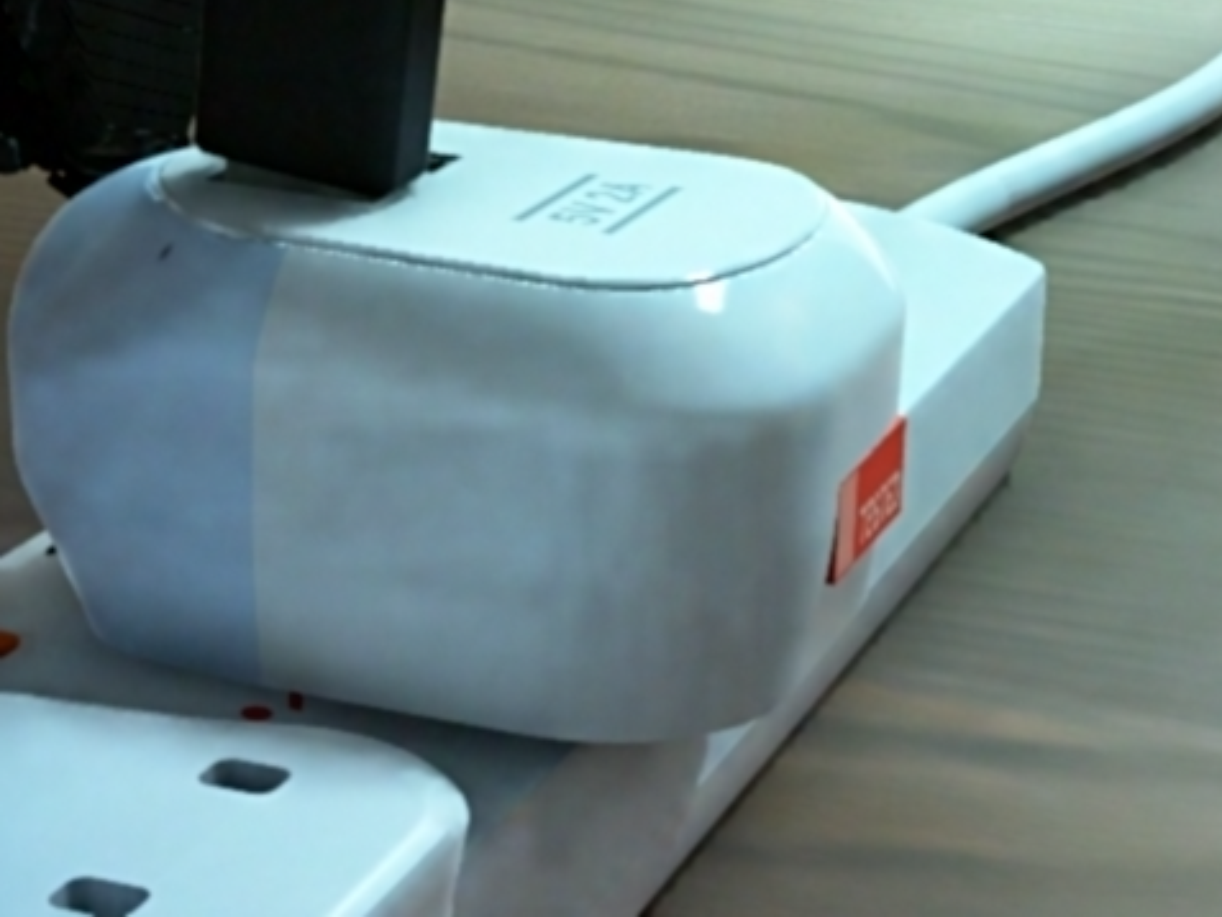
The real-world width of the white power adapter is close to 6.7 cm.
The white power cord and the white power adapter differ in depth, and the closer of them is the white power adapter.
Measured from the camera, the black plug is 22.8 cm away.
